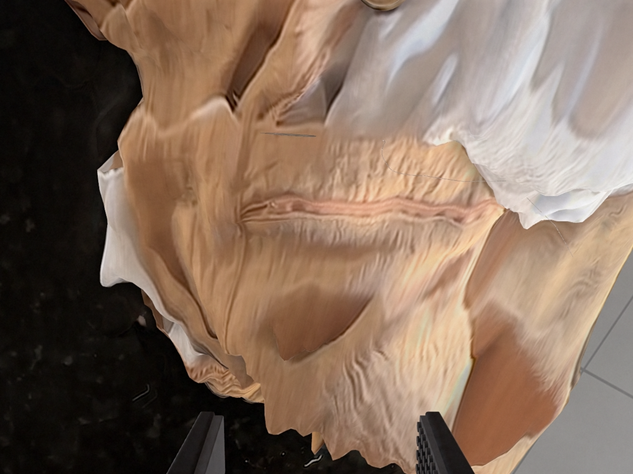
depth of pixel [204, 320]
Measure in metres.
Approximately 0.266 metres.
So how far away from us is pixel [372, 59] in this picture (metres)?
Approximately 0.224 metres.
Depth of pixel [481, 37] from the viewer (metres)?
Approximately 0.222 metres.
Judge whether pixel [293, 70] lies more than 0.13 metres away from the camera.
Yes.
